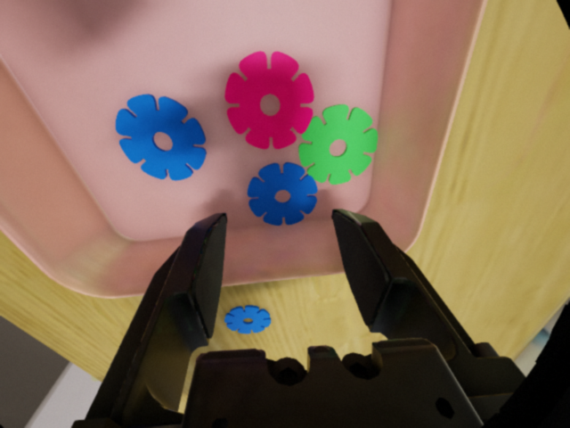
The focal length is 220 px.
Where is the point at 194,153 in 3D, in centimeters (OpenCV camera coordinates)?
(-4.7, -3.1, 11.4)

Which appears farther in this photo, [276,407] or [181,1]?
[181,1]

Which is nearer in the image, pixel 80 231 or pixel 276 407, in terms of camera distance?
pixel 276 407

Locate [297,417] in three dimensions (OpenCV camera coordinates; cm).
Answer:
(0.1, 2.3, 2.5)

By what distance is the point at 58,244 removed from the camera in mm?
110

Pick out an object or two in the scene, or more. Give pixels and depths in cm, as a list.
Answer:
- blue snowflake block (147,105): 10.1 cm
- pink snowflake block (280,87): 10.0 cm
- green snowflake block (322,136): 11.3 cm

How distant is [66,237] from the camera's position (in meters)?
0.113

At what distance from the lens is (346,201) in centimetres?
13.8

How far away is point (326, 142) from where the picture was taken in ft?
0.377

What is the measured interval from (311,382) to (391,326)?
5.6 centimetres

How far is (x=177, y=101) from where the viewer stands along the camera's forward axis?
10.3cm

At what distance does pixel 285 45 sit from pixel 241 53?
0.062ft

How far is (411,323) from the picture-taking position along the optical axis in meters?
0.061

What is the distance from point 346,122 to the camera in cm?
11.0

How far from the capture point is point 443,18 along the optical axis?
0.070 metres

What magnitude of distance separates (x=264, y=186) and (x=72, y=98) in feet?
0.315

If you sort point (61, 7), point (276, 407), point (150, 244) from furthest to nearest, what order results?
point (150, 244), point (61, 7), point (276, 407)

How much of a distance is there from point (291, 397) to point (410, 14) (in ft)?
0.390
